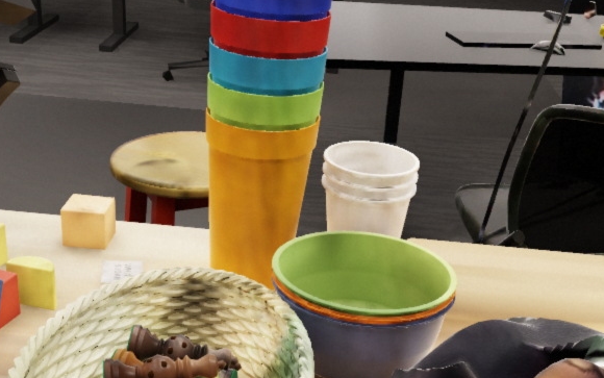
Tell me the distance from the camera to the white nested cups at (369, 202).
(1) 23 cm
(2) 68 cm
(3) 14 cm
(4) 40 cm
2
Estimate the distance from the camera to the spot at (392, 359).
(1) 58 cm
(2) 124 cm
1
What's the depth to the spot at (389, 46)?
(1) 245 cm
(2) 155 cm
(3) 389 cm
1
From the camera, how far is the spot at (148, 364)?
(1) 187 cm
(2) 99 cm
(3) 28 cm
(4) 52 cm
4
The tan block at (94, 221) is how far from the camera?
(1) 146 cm
(2) 75 cm
(3) 39 cm
(4) 20 cm
2
How far is the spot at (152, 178) from me, looking through this camera?
(1) 325 cm
(2) 170 cm
2
